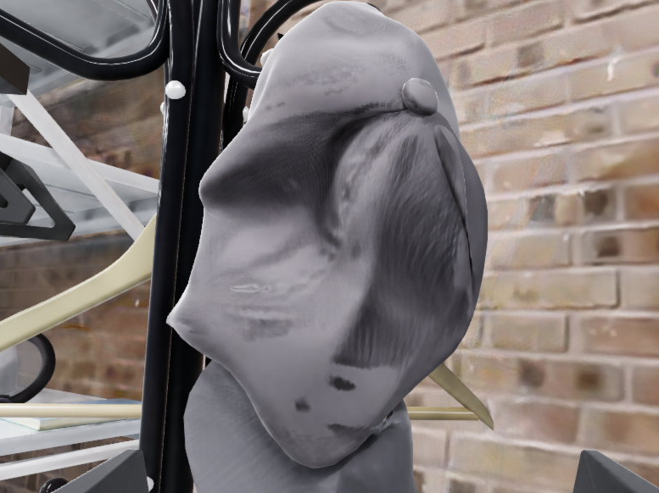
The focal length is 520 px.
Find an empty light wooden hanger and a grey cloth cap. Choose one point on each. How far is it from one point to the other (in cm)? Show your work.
Empty light wooden hanger: at (44, 314), depth ≈ 37.8 cm
Grey cloth cap: at (318, 304), depth ≈ 20.6 cm
Difference across the image ≈ 21.8 cm
Depth difference = 37.8 - 20.6 = 17.2 cm
Straight-line distance = √(difference across the image² + depth difference²) = √(21.8² + 17.2²) = 27.8 cm
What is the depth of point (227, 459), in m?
0.24
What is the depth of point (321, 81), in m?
0.20
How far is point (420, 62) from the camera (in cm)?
21.8
